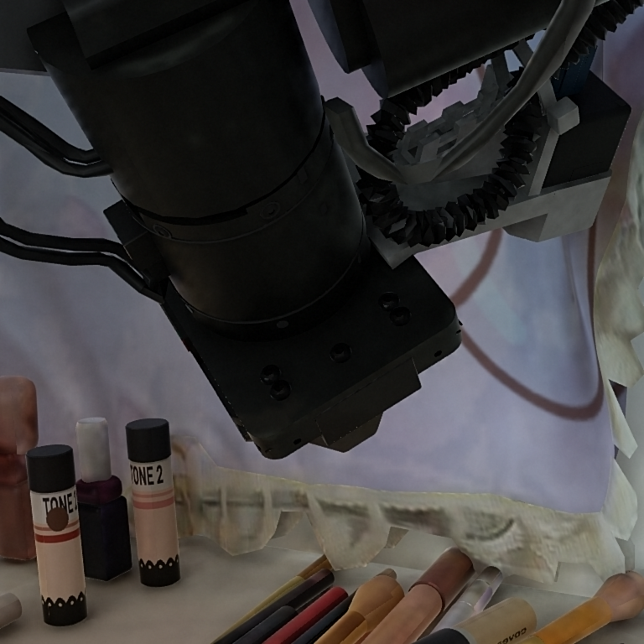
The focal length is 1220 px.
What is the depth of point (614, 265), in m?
0.41
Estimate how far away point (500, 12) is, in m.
0.27
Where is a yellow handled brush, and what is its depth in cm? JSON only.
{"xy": [623, 589], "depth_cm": 48.3}
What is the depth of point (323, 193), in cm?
30.5
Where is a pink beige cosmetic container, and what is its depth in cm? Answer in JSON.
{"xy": [157, 521], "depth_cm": 55.3}
